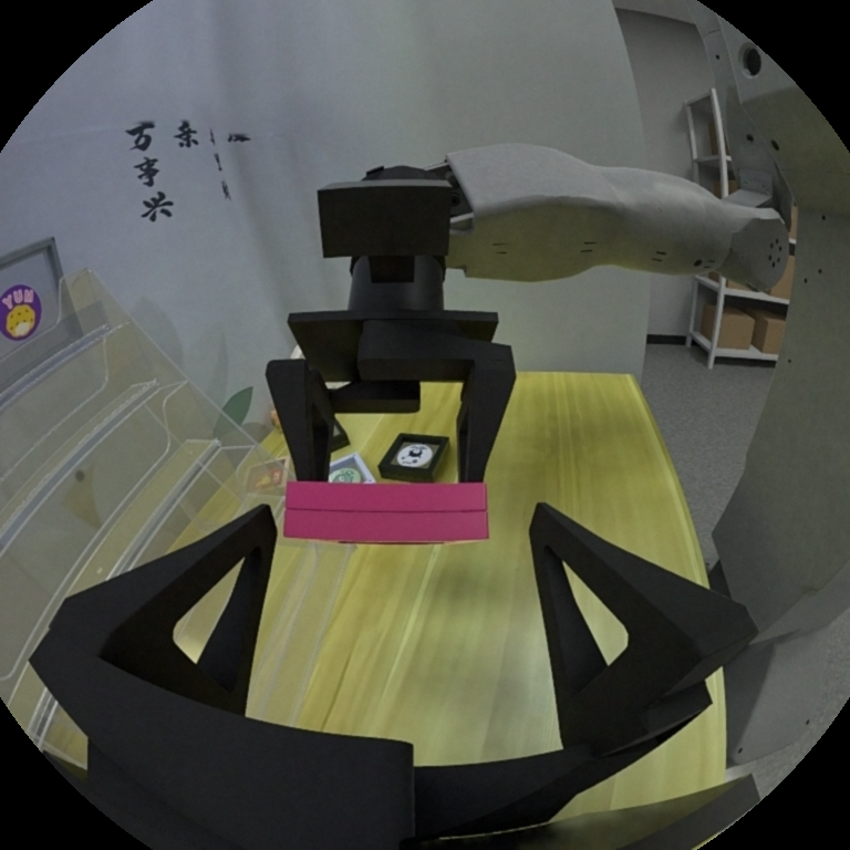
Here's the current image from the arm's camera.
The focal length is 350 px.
Question: Set the gripper width for the pink box @ (454, 518): how wide is it?
Options: 2 centimetres | 3 centimetres
Answer: 2 centimetres

Question: Which of these is closer to the viewer: the pink box @ (454, 518) or the black box @ (401, 464)?
Options: the black box | the pink box
Answer: the pink box

Question: What's the length of the vector from the black box @ (401, 464) to the pink box @ (454, 518)?
Options: 54 centimetres | 30 centimetres
Answer: 30 centimetres

